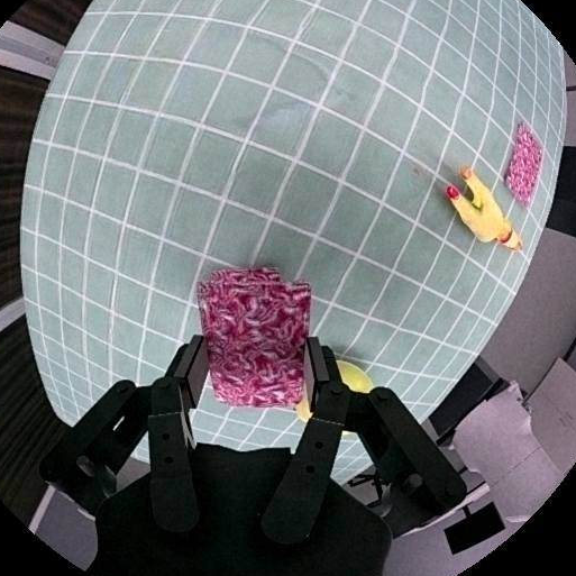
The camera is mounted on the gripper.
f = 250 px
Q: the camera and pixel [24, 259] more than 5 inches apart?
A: yes
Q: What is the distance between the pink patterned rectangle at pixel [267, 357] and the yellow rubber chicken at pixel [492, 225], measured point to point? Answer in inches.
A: 8.4 inches
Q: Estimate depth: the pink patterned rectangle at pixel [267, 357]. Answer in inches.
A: 5.1 inches
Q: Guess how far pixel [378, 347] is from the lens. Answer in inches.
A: 9.3 inches
